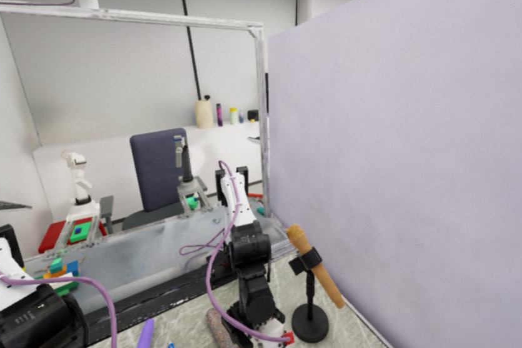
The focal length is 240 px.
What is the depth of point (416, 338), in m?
0.625
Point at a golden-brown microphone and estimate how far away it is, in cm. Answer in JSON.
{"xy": [319, 273], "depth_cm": 63.4}
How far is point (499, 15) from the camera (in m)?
0.416
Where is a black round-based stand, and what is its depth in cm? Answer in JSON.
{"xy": [308, 323], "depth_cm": 69.8}
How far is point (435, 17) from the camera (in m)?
0.504
